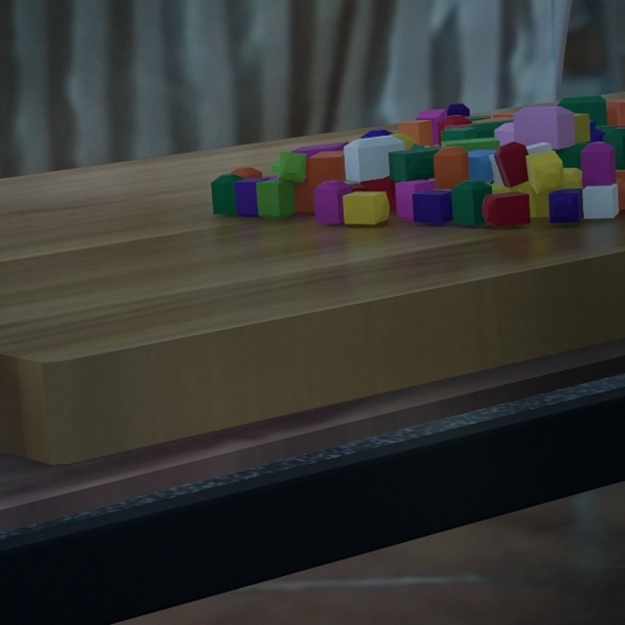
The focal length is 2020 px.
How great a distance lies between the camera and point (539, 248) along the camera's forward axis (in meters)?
0.516

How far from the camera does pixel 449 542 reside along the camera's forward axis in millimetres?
1787

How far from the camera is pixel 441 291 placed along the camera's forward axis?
47.2 cm

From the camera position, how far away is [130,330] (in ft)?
1.461

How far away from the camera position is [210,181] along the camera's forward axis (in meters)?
0.702

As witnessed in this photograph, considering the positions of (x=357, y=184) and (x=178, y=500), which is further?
(x=357, y=184)

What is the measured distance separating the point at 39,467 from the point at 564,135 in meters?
0.224

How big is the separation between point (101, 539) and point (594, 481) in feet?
0.418

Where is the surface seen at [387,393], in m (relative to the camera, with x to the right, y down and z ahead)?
(0.017, 0.019, 0.466)

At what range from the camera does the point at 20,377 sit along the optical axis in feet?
1.395

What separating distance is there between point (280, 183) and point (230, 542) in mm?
207

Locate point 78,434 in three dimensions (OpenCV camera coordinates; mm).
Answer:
(-49, 25, 422)

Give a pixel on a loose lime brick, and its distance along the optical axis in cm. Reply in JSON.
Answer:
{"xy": [269, 198], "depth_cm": 59.9}

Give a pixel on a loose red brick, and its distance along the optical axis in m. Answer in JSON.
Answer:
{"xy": [517, 209], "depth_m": 0.549}

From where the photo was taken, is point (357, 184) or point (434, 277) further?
point (357, 184)

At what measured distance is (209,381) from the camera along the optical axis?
43.9 centimetres

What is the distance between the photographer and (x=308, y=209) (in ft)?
1.978

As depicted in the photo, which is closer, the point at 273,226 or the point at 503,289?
the point at 503,289

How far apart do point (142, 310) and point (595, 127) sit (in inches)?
9.04
